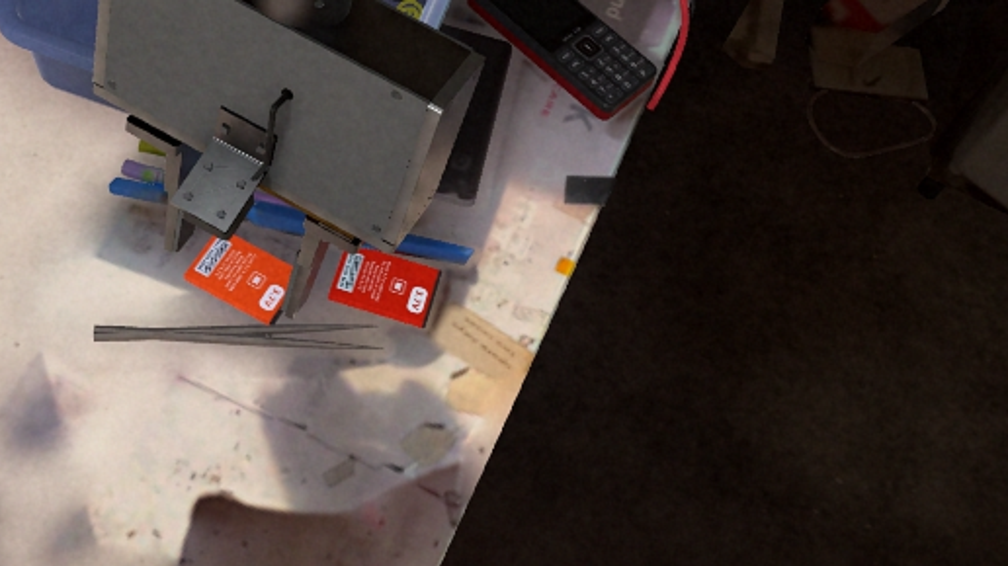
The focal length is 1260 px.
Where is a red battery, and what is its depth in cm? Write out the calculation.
Position in the image: (385, 280)
Opposite edges: (336, 270), (433, 299)
Span in pixels = sqrt((433 - 336)**2 + (299 - 270)**2) = 101 px
Real span ~ 5.2 cm
Distance from the camera = focal length * real span / span in pixels = 1260 * 5.2 / 101 = 64.9 cm
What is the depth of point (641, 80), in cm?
72.2
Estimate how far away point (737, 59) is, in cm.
182.3
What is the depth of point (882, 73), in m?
1.84
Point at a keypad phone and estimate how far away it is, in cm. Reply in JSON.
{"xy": [526, 24], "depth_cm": 72.8}
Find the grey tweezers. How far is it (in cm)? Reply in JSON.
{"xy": [198, 332], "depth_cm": 61.8}
